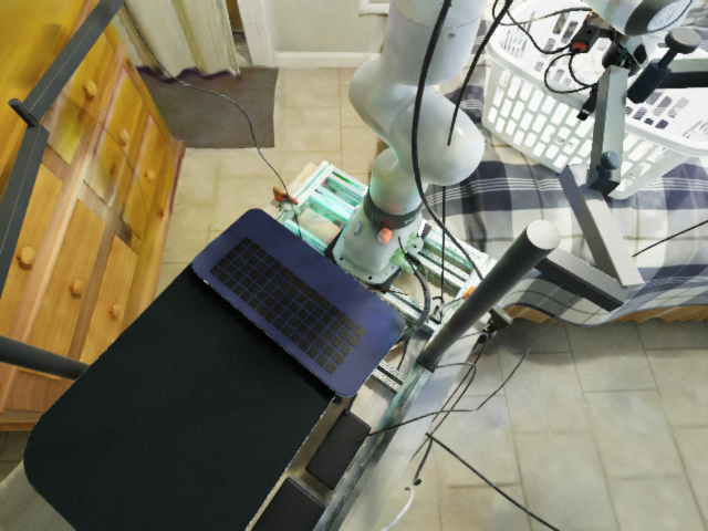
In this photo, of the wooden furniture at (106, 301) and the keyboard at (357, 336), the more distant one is the wooden furniture.
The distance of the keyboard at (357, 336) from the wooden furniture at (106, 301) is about 1.07 m.
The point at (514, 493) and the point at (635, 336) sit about 0.84 m from each other.
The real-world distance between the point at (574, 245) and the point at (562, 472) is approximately 0.90 m.
